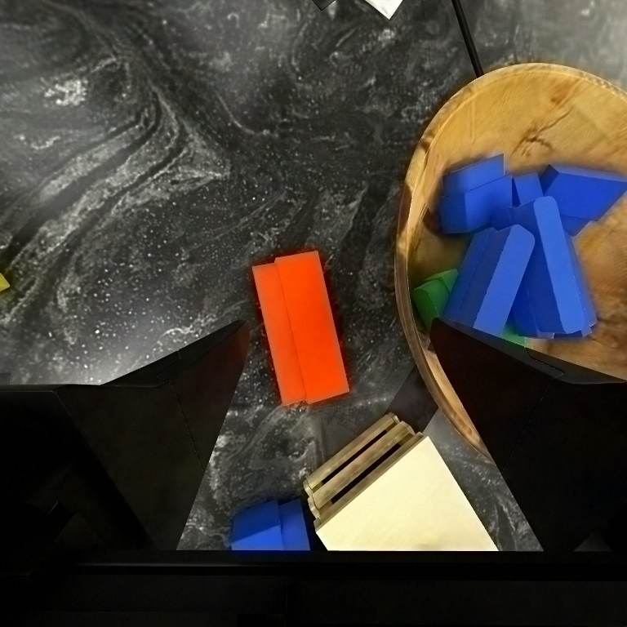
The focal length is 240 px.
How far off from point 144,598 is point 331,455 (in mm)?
233

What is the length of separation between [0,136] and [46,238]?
0.292 feet

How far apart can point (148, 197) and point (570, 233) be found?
1.450 ft

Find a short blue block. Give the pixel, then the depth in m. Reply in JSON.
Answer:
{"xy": [466, 198], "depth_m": 0.236}

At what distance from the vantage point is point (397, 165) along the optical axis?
27.3 cm

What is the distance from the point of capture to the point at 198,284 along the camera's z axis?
0.735 feet

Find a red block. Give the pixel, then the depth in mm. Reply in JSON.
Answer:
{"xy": [307, 324], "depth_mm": 210}

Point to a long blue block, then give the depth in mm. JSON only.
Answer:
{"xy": [486, 283], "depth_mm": 202}

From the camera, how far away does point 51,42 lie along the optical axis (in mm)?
210

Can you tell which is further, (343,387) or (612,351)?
(612,351)

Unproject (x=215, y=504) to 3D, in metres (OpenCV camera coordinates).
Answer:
(-0.087, 0.169, 0.217)

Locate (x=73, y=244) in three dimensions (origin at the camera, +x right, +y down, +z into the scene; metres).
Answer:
(-0.202, -0.058, 0.205)

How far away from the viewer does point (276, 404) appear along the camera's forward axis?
0.233 metres

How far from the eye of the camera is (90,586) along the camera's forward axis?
0.035 metres

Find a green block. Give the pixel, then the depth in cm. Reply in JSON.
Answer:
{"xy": [432, 294], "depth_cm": 23.4}

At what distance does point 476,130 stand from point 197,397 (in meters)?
0.309

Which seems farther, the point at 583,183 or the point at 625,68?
the point at 625,68

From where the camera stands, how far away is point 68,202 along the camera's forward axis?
20.6cm

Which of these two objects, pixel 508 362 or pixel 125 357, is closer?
pixel 508 362

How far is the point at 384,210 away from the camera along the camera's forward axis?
0.876 feet

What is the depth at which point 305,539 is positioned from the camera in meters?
0.203
